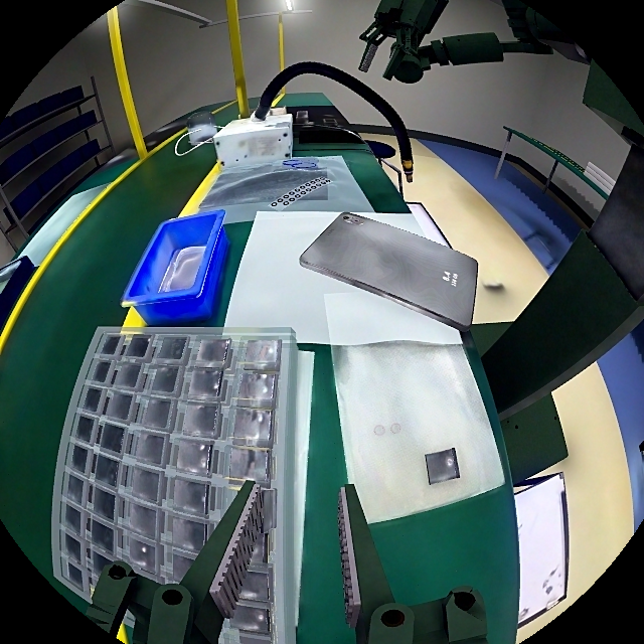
For a straight-on approach to the gray tablet, shift the end effector 9 cm right and 14 cm up.
Relative to my fingers, the spot at (398, 247) is on my right.
In the camera picture, the vertical way to aim at the white rectangular sheet at (267, 296) is up.
Of the blue bin at (148, 290) and the spot at (466, 381), the one closer to the gripper's fingertips is the spot at (466, 381).
